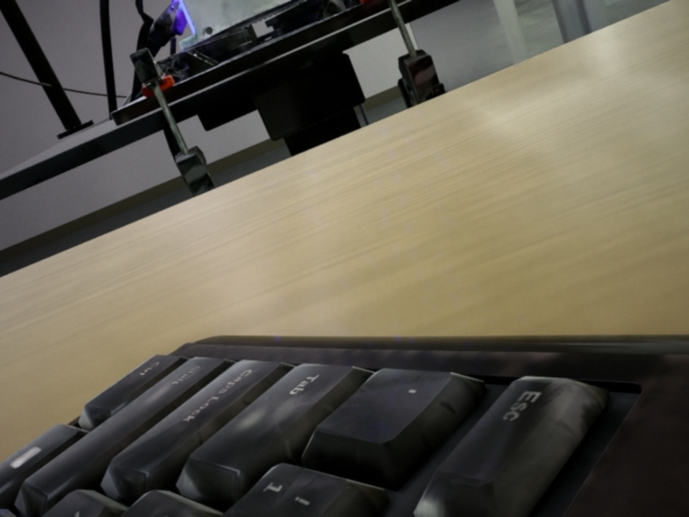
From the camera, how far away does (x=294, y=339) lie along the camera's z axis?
130mm

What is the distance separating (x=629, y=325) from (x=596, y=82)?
7.82 inches

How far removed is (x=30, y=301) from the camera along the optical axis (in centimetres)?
33.8

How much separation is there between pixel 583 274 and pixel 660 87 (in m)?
0.14

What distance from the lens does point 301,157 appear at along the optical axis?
0.41 metres

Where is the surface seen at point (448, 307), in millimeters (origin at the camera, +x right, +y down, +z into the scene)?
(24, 11, 160)

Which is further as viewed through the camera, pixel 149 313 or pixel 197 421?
pixel 149 313

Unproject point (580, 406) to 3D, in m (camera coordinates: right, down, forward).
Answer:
(0.023, 0.014, 0.068)

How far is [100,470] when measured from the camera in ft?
0.36

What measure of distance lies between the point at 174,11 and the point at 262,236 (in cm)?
60.3

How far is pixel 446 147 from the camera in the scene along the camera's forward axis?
29.4cm

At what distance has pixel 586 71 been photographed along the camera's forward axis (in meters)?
0.32

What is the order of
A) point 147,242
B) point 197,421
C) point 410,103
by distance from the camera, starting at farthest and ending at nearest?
point 410,103 > point 147,242 > point 197,421

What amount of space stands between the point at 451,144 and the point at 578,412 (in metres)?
0.24

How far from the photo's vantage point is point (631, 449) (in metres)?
0.06

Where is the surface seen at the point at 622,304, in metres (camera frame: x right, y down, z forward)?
(0.053, 0.009, 0.132)

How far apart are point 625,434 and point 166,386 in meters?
0.09

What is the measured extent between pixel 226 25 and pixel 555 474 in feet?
2.29

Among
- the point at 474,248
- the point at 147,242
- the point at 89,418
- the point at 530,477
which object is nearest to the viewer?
the point at 530,477

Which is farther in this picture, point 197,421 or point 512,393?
point 197,421

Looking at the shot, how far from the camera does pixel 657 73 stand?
0.27m

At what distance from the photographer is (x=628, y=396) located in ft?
0.23

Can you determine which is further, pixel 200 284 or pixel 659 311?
pixel 200 284
